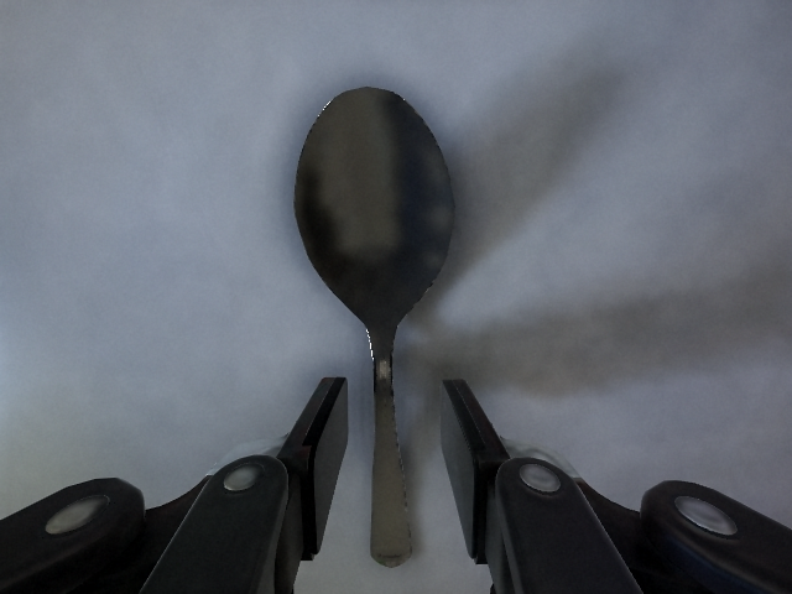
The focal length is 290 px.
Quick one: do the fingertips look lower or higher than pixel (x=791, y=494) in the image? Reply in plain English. The fingertips are higher in the image.
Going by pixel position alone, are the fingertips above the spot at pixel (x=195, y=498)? Yes.
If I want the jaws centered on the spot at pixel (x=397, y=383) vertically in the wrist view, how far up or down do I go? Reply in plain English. In the wrist view, the vertical jog that puts the tool tip in line with the spot at pixel (x=397, y=383) is 0.2 inches up.
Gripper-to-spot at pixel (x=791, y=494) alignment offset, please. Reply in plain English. To point right at the spot at pixel (x=791, y=494), I need to shift 6.1 inches right and 1.8 inches down.
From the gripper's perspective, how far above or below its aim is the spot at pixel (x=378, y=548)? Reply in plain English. The tool-frame vertical offset from the gripper line to the spot at pixel (x=378, y=548) comes out to 2.8 inches down.
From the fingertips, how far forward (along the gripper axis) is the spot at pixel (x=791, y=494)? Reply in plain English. Along the gripper's pointing direction, the spot at pixel (x=791, y=494) lies ahead of the fingertips by 0.7 inches.
